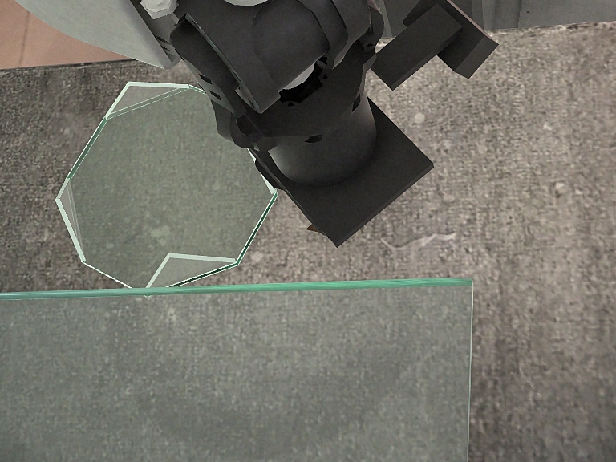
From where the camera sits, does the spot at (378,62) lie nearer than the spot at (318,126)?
no
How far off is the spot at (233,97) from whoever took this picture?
about 35.9 centimetres
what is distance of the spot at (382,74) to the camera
about 45.8 centimetres
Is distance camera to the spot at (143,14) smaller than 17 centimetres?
no
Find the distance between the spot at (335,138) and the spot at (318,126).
about 1.9 centimetres
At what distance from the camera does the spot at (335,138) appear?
about 41.6 centimetres
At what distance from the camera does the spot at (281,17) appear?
about 33.4 centimetres
